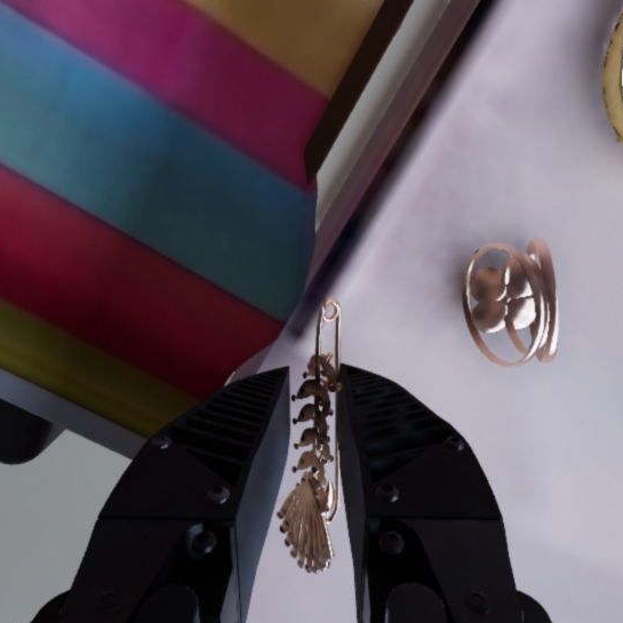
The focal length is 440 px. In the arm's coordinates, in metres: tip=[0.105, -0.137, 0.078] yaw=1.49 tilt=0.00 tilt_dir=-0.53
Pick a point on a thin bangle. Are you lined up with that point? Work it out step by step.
Thin bangle: at (612, 98)
Going straight down, the gripper lands at: (319, 347)
Error right in the image: about 0.096 m
Error up in the image: about 0.090 m
Image right, in the arm's axes = (cos(yaw), sin(yaw)) = (cos(1.49), sin(1.49)) = (0.081, 0.997)
Image up, in the arm's axes = (-sin(yaw), cos(yaw)) = (-0.997, 0.081)
Move = error right * image right + error up * image up = 0.096 * (0.081, 0.997) + 0.090 * (-0.997, 0.081) = (-0.082, 0.103) m
New position = tip + move = (0.105, -0.137) + (-0.082, 0.103) = (0.023, -0.034) m
Length of the move = sqrt((-0.082)^2 + 0.103^2) = 0.132 m
Lined up (within 0.02 m)? 0.132 >= 0.02, so no
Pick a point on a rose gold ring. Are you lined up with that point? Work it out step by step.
Rose gold ring: at (503, 290)
Going straight down, the gripper lands at: (319, 347)
Error right in the image: about 0.068 m
Error up in the image: about 0.027 m
Image right, in the arm's axes = (cos(yaw), sin(yaw)) = (cos(1.49), sin(1.49)) = (0.081, 0.997)
Image up, in the arm's axes = (-sin(yaw), cos(yaw)) = (-0.997, 0.081)
Move = error right * image right + error up * image up = 0.068 * (0.081, 0.997) + 0.027 * (-0.997, 0.081) = (-0.021, 0.070) m
New position = tip + move = (0.105, -0.137) + (-0.021, 0.070) = (0.084, -0.067) m
Length of the move = sqrt((-0.021)^2 + 0.070^2) = 0.073 m
Lined up (within 0.02 m)? 0.073 >= 0.02, so no
